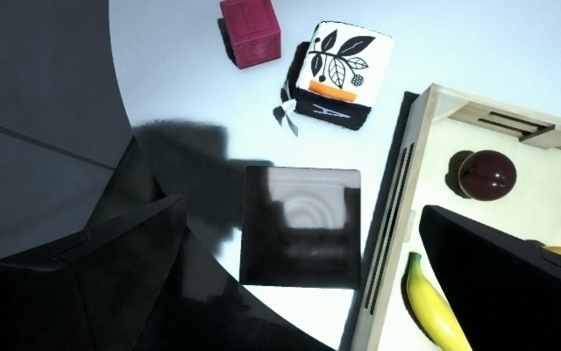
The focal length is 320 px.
Which of the point at (436, 65) and the crimson cube seen at (244, 36) is at the greater distance from the camera? Format: JSON
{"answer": "point at (436, 65)"}
Verify: the point at (248, 268) has smaller depth from the camera than the dark fruit seen at (494, 174). Format: JSON
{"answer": true}
Range to the grey block seen at (324, 233) (centimeters)? Format: JSON
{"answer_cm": 14.4}
Estimate depth: the point at (138, 349). (in centimeters) Format: JSON
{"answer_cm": 99.7}
Is the point at (408, 215) at a shallower depth than the point at (363, 225)? Format: JSON
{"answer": true}
what depth is the point at (192, 253) at
(in centimeters) Format: JSON
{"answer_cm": 104.5}
Report the depth value at the point at (194, 275). (in centimeters) Format: JSON
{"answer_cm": 103.3}
